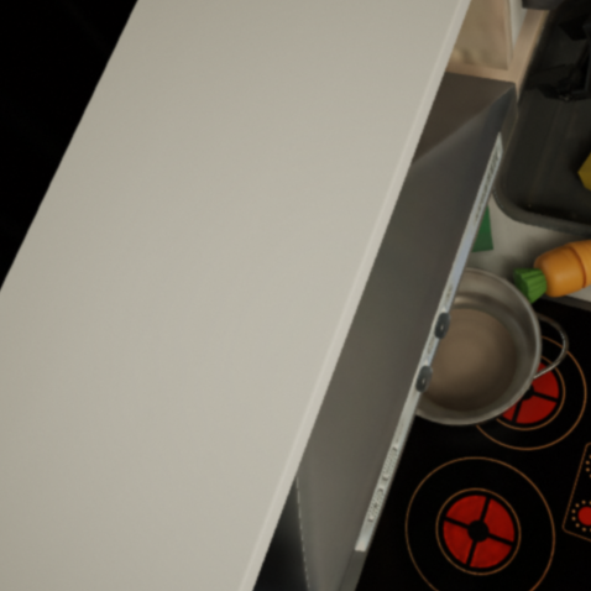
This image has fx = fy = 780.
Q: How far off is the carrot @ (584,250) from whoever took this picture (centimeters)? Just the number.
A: 59.2
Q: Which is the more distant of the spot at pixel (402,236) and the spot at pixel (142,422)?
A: spot at pixel (402,236)
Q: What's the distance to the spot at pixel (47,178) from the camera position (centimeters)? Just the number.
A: 128.7
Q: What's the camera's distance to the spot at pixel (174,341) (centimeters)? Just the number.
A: 25.5
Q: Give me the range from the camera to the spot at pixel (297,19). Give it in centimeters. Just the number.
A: 28.1
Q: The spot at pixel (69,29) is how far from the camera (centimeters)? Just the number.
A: 124.1
